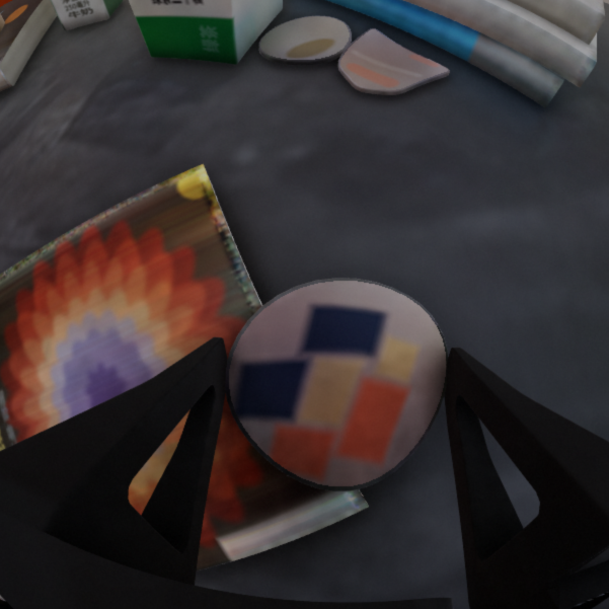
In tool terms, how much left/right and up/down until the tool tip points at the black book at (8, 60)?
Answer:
293 millimeters left; 142 millimeters up
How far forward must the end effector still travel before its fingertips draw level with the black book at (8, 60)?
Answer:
169 millimeters
